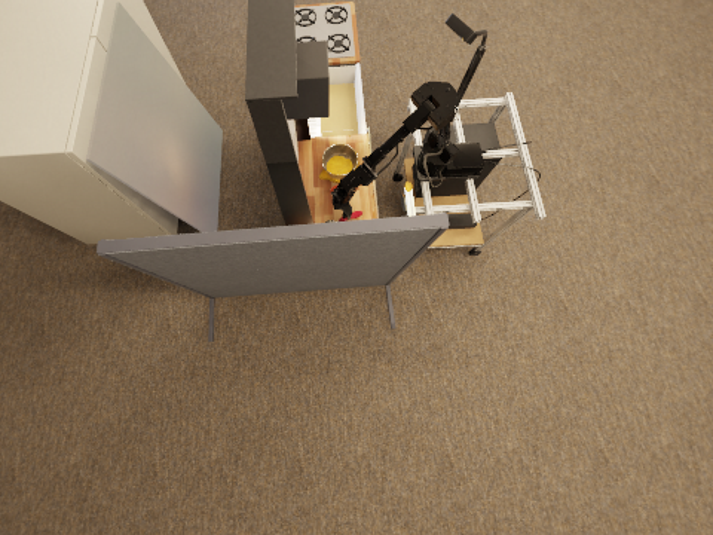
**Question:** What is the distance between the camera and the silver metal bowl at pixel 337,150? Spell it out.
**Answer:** One hundred eight centimetres

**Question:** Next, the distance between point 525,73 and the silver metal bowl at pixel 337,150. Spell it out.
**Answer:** One hundred fifty-one centimetres

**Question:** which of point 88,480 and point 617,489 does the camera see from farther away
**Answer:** Point 617,489

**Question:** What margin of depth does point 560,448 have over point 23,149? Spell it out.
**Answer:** Fifty-nine centimetres

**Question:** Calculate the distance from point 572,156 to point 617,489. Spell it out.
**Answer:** One hundred forty-nine centimetres

